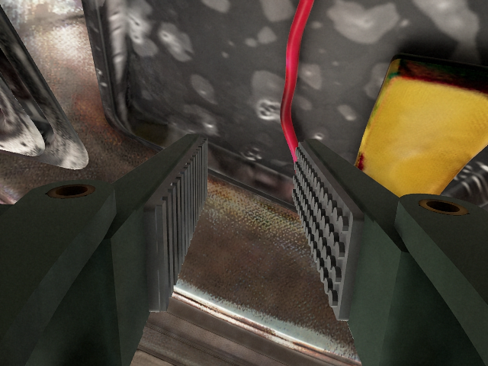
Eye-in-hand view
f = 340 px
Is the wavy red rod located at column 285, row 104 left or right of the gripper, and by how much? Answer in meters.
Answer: right: 0.02
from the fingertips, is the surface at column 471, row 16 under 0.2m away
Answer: Yes
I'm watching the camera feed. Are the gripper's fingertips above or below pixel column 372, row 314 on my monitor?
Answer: Above
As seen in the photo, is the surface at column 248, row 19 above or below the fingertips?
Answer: Above
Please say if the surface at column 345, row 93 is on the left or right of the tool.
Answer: right
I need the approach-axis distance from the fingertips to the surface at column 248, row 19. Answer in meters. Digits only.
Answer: 0.09
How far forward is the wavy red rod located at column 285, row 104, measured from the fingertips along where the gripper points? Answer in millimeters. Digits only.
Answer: 96
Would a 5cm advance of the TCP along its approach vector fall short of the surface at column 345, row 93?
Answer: Yes
